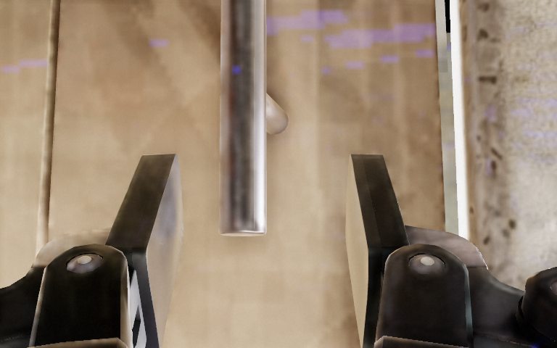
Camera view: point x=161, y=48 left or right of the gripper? Hmm, left.
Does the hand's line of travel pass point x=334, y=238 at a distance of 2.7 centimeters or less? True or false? False.
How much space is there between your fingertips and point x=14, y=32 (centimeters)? The gap is 13.8 centimeters.
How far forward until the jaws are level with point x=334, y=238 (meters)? Around 0.037 meters to go.
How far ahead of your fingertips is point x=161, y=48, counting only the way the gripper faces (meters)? Approx. 0.086 meters.
